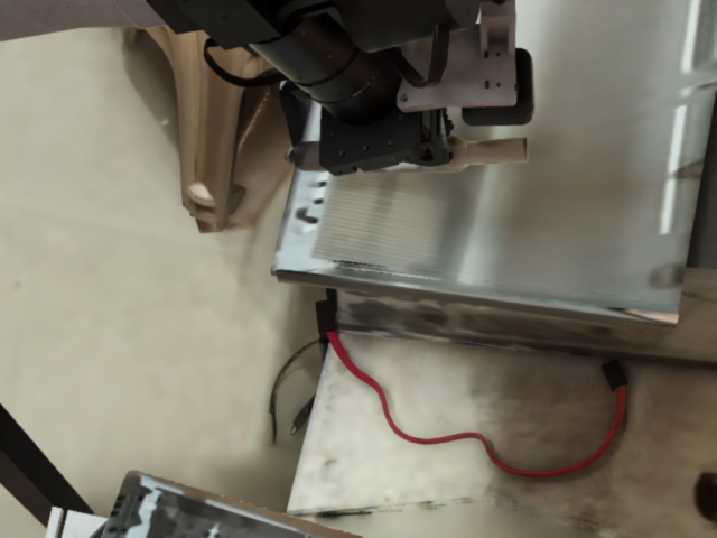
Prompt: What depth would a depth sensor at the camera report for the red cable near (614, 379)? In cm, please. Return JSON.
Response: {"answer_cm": 107.8}

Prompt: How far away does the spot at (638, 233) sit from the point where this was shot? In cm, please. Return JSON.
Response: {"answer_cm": 93.0}

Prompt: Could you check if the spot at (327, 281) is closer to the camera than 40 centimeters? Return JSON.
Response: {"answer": false}

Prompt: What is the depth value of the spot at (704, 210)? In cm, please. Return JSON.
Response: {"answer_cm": 95.4}

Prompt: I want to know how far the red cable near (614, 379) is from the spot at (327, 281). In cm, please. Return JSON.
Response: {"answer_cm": 28.5}

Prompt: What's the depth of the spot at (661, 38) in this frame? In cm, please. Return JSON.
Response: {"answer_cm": 99.5}

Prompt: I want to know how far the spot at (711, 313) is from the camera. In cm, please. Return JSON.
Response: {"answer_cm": 100.1}

